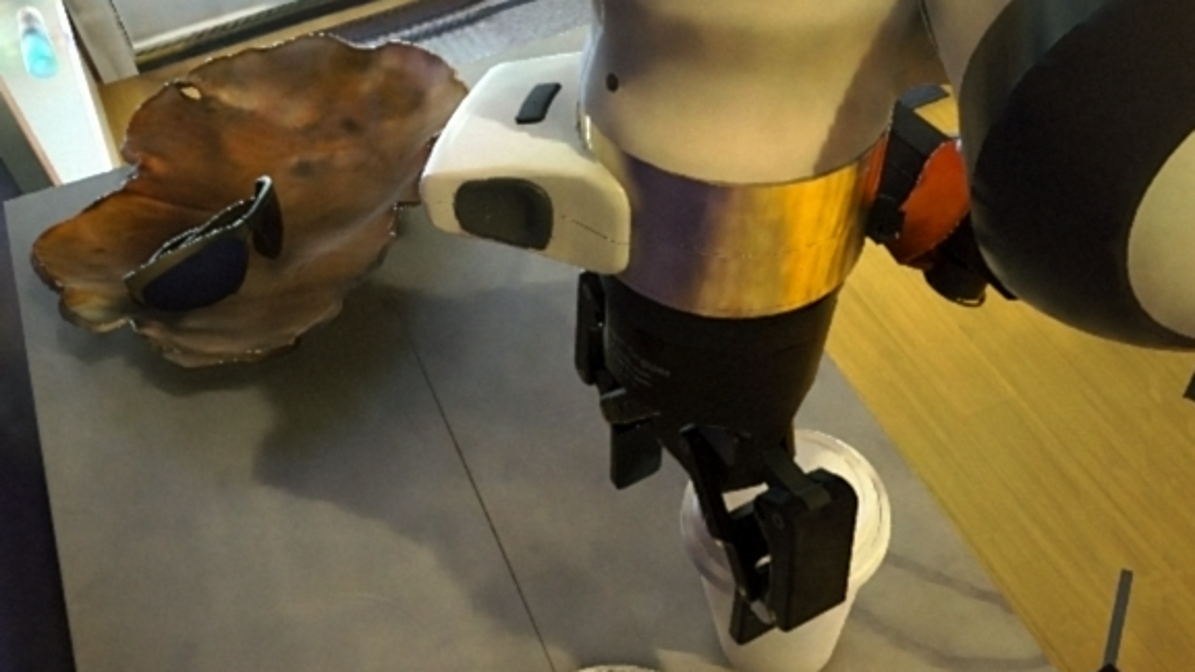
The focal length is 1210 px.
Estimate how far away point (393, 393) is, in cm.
71.7
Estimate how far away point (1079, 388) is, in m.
1.661
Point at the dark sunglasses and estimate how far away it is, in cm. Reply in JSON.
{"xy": [193, 256], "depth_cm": 70.9}
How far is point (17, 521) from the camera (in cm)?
73.7
